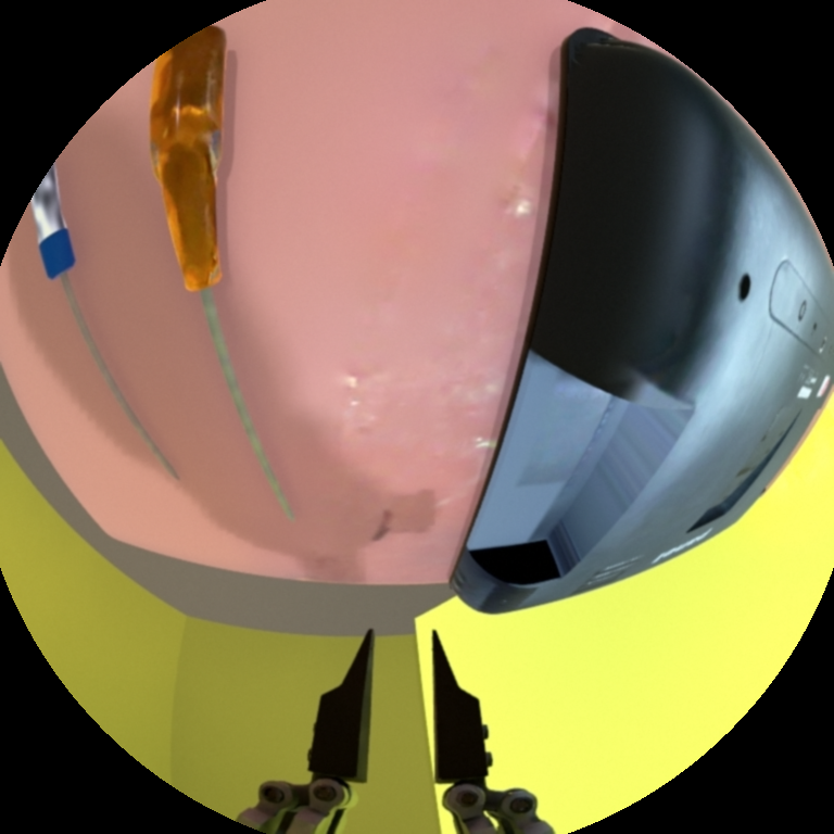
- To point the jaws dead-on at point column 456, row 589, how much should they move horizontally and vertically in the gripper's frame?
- 4 centimetres right, 9 centimetres down
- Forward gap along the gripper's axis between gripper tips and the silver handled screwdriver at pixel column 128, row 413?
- approx. 3 centimetres
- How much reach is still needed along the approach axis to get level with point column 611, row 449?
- approx. 5 centimetres
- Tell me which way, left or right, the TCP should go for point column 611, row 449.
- right
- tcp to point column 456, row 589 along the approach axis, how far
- approx. 10 centimetres
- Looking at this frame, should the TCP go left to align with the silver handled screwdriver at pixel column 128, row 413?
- yep
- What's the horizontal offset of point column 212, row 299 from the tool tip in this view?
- 6 centimetres left
